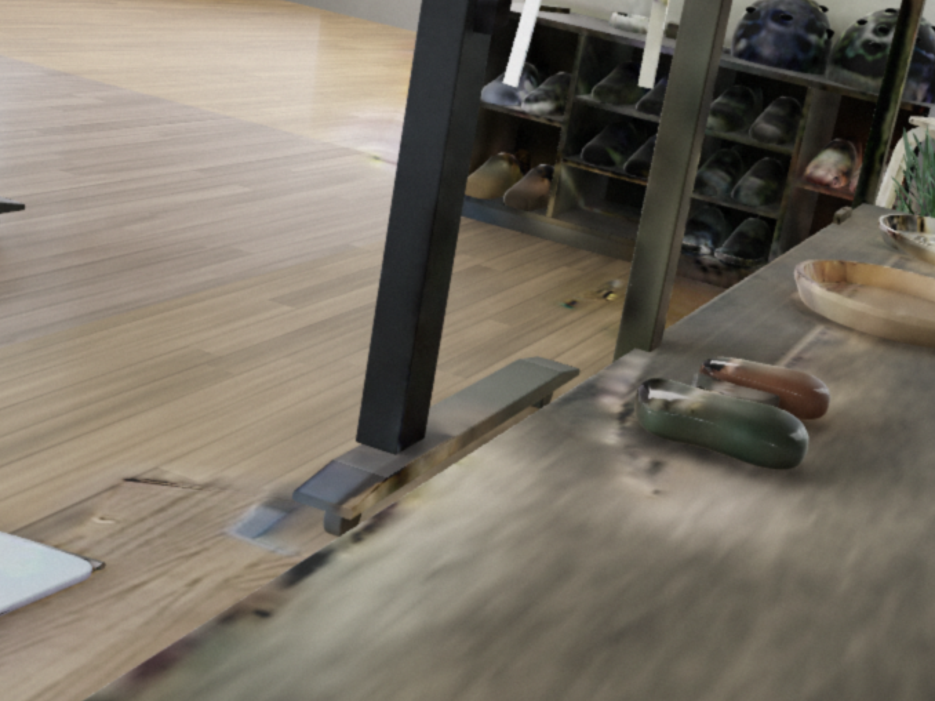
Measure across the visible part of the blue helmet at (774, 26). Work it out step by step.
Real span ~ 20.2 cm
Endpoints: (740, 18), (832, 41)
Apparent span = sqrt((832 - 740)**2 + (41 - 18)**2) = 95 px
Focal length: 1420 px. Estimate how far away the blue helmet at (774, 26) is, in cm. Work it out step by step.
Depth = focal length * real span / apparent span = 1420 * 20.2 / 95 = 301.9 cm
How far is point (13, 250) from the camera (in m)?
2.280
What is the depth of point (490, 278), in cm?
271.4
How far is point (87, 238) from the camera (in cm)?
243.1
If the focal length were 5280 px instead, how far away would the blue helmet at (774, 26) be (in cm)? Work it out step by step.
Depth = focal length * real span / apparent span = 5280 * 20.2 / 95 = 1122.7 cm
